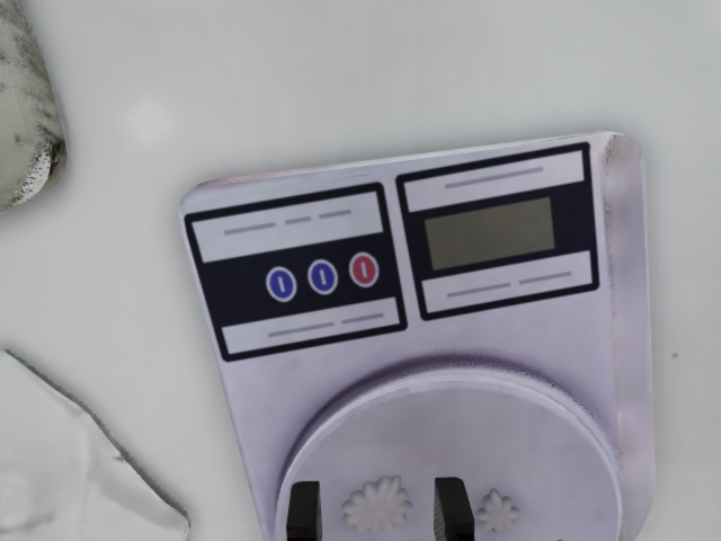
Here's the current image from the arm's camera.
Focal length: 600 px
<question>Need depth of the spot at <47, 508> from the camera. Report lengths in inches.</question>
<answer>10.2</answer>
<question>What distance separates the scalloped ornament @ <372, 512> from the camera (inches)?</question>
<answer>9.1</answer>
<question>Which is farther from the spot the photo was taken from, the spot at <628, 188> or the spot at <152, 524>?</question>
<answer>spot at <152, 524></answer>
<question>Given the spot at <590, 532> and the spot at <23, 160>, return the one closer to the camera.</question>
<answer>spot at <23, 160></answer>
